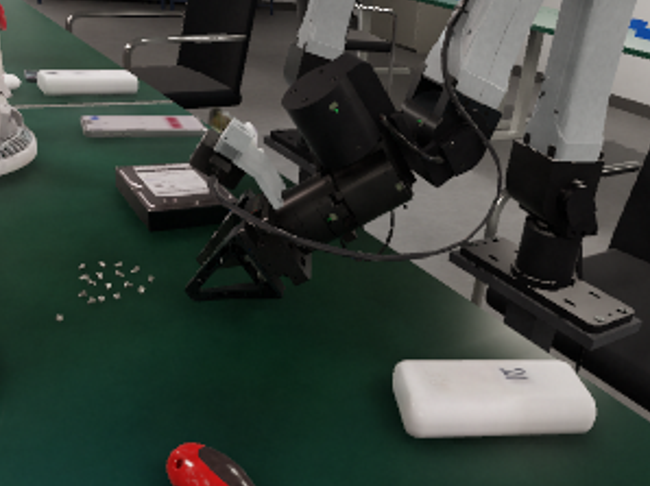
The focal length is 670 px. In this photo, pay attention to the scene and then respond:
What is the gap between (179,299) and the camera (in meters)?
0.626

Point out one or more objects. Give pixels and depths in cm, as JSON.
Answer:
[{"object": "white case", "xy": [454, 391], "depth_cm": 46.8}]

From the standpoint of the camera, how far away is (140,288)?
631 millimetres

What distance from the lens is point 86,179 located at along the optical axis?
34.67 inches

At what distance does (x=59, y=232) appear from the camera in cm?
73.8

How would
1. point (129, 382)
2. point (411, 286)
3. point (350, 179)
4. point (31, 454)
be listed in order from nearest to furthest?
point (31, 454)
point (129, 382)
point (350, 179)
point (411, 286)

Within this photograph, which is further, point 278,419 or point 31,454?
point 278,419

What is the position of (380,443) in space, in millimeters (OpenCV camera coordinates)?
(41, 142, 459)

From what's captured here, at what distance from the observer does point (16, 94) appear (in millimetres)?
1209

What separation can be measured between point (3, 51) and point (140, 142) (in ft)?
2.141

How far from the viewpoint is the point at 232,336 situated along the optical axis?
57.4cm

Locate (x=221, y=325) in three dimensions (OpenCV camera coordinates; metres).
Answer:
(-0.086, 0.074, 0.589)

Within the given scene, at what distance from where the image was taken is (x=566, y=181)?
1.986 ft

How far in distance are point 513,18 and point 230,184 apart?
10.34 inches

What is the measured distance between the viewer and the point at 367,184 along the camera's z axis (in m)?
0.547

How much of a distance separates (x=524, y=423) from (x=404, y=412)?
0.087 m

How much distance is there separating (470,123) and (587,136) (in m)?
0.140
